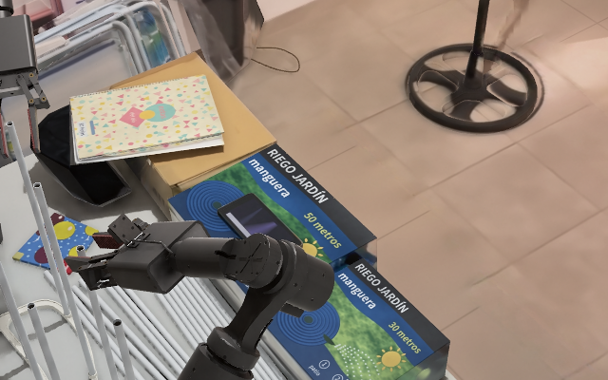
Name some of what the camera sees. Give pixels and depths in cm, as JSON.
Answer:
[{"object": "patterned notebook", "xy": [193, 107], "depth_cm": 204.6}, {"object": "white rod", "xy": [58, 286], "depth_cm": 179.1}]

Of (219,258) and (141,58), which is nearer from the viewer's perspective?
(219,258)

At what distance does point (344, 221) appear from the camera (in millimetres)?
1859

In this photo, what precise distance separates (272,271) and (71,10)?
1953 mm

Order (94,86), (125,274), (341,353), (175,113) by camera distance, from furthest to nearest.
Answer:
(94,86), (175,113), (341,353), (125,274)

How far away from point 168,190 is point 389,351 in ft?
1.836

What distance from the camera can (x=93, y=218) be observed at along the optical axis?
2048mm

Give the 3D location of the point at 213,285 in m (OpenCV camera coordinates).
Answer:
(-0.175, 0.185, 1.908)

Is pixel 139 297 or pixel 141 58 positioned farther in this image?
pixel 141 58

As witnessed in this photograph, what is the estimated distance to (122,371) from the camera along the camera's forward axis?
5.824 feet

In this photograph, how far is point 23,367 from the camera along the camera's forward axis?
1.792m

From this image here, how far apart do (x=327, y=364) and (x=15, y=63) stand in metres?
0.718

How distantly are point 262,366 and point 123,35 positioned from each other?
1.483m

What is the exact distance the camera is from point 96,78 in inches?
114.16

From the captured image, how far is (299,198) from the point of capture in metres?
1.904

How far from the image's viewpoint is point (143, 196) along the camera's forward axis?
2.090 metres

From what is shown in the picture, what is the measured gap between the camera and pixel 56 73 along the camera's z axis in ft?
9.198

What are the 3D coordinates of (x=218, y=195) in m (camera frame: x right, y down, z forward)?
(-0.167, 0.010, 1.918)
